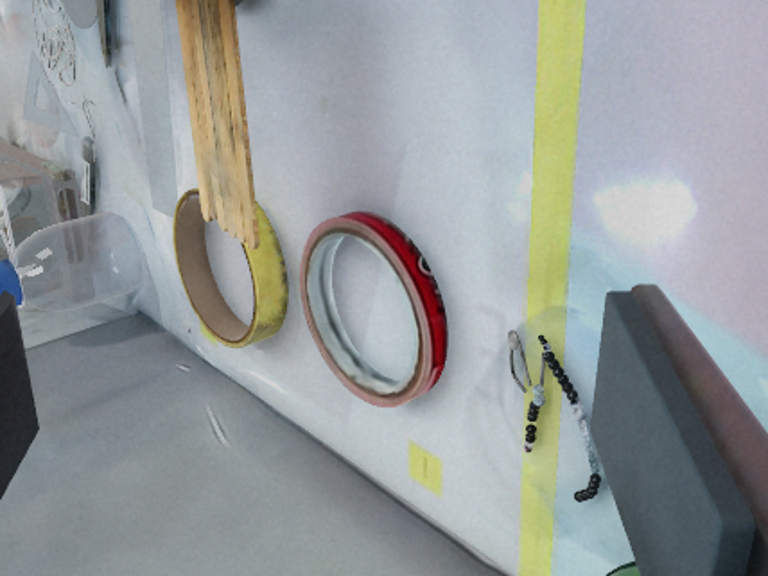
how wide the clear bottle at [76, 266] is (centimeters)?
around 7.3 centimetres

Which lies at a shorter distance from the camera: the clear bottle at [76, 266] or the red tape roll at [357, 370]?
the red tape roll

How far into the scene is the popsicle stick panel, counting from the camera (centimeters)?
around 30.2 centimetres

